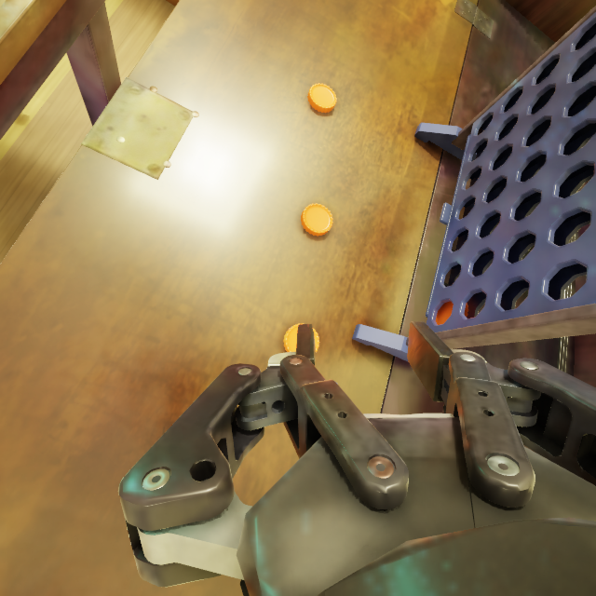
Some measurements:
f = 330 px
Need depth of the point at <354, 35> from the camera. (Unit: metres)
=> Roughly 0.402 m from the viewpoint.
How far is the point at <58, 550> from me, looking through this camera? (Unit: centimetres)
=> It's roughly 21.8 cm from the lens.
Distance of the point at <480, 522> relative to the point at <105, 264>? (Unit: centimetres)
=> Straight line: 28.4 cm.
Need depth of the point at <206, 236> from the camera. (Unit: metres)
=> 0.294 m.
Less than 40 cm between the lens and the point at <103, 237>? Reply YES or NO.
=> YES
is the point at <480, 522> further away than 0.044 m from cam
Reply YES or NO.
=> YES
